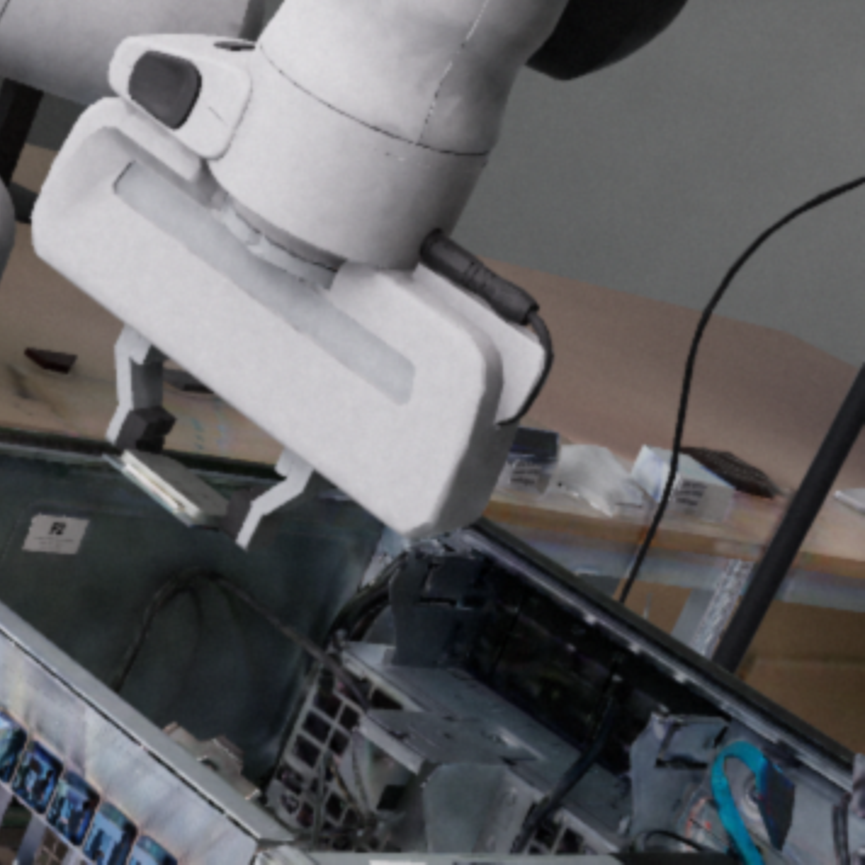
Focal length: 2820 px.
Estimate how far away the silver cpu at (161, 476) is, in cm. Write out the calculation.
True size ~ 4.3 cm
Edges: (127, 449), (218, 521)
Size in the image = sqrt((218 - 127)**2 + (521 - 449)**2) = 116 px
Depth = focal length * true size / size in the image = 2820 * 4.3 / 116 = 104.5 cm
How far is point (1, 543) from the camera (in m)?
1.21
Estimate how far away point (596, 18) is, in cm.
100.4
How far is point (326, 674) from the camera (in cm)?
132.9
